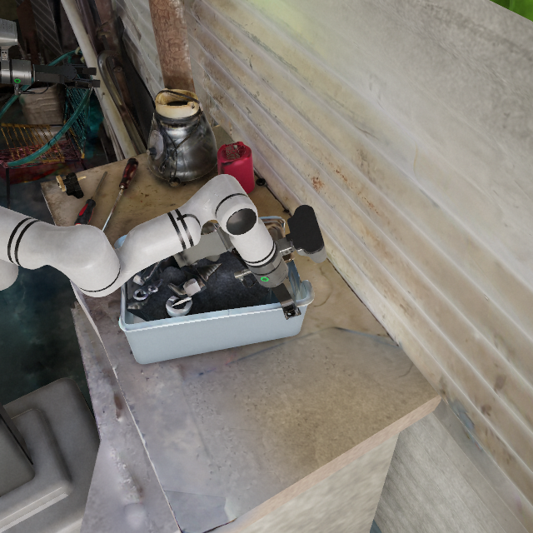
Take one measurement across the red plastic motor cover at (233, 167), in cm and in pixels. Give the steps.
Physical size ≈ 8.8 cm
Edge pixels: (218, 169), (253, 166)
Apparent size = sqrt((253 - 218)^2 + (169 - 166)^2) = 35 px
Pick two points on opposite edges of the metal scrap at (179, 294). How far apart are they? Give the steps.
Physical size ≈ 9.0 cm
Edge pixels: (167, 312), (195, 274)
Apparent size = sqrt((195 - 167)^2 + (312 - 274)^2) = 47 px
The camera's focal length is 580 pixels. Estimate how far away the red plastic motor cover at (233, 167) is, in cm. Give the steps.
Depth = focal length * physical size / apparent size = 580 * 8.8 / 35 = 145.8 cm
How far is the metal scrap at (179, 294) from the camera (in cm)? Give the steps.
Depth = focal length * physical size / apparent size = 580 * 9.0 / 47 = 111.1 cm
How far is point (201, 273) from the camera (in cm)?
109.9
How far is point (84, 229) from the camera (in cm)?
74.7
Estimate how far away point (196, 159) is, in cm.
150.0
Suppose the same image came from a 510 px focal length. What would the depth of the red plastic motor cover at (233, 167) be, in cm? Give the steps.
Depth = focal length * physical size / apparent size = 510 * 8.8 / 35 = 128.2 cm
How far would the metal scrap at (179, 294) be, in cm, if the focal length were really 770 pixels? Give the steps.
Depth = focal length * physical size / apparent size = 770 * 9.0 / 47 = 147.4 cm
